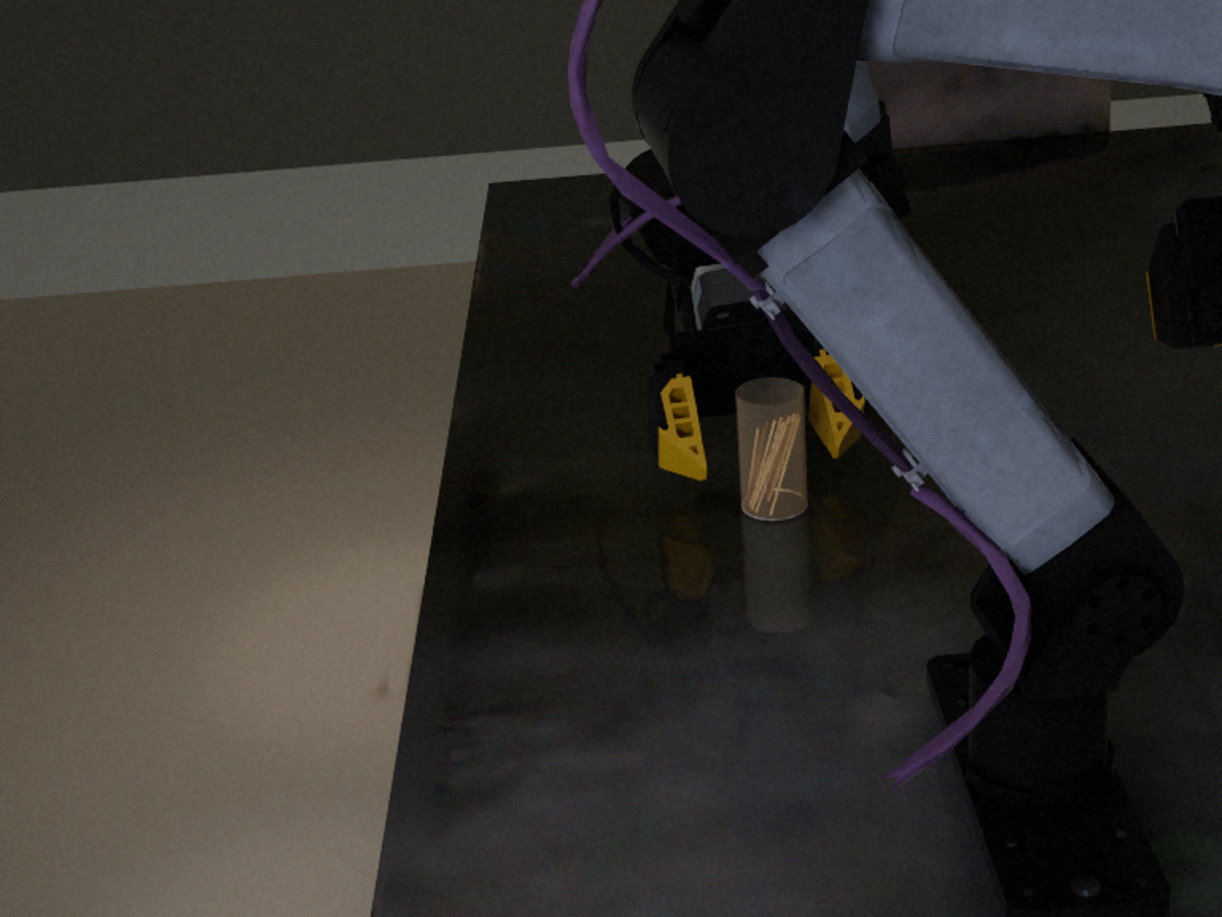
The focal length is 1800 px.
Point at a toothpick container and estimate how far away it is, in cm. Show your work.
Position in the image: (761, 405)
Edge pixels: (769, 377), (774, 520)
Size in pixels = sqrt((774 - 769)^2 + (520 - 377)^2) = 143 px
Physical size ≈ 8.9 cm
Distance from the camera = focal length * physical size / size in pixels = 1800 * 8.9 / 143 = 112.0 cm
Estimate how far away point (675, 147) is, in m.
0.643
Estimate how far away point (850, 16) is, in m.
0.631
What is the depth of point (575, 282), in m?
1.210
